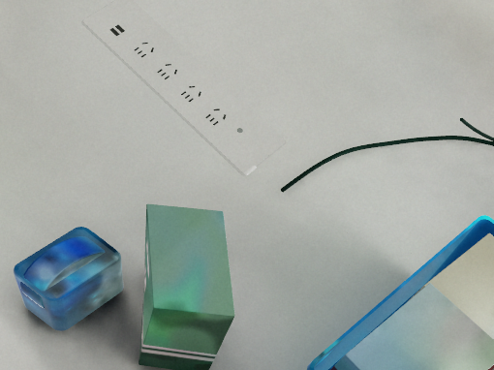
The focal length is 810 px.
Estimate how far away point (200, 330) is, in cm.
70.0
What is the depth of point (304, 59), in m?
1.00
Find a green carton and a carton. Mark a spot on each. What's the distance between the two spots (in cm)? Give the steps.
Green carton: at (202, 316), depth ≈ 67.7 cm
Carton: at (194, 364), depth ≈ 78.0 cm
Difference in the image plane ≈ 5.8 cm
Depth difference = 78.0 - 67.7 = 10.3 cm
Total distance = √(difference in the image plane² + depth difference²) = √(5.8² + 10.3²) = 11.8 cm
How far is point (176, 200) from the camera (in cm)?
89.2
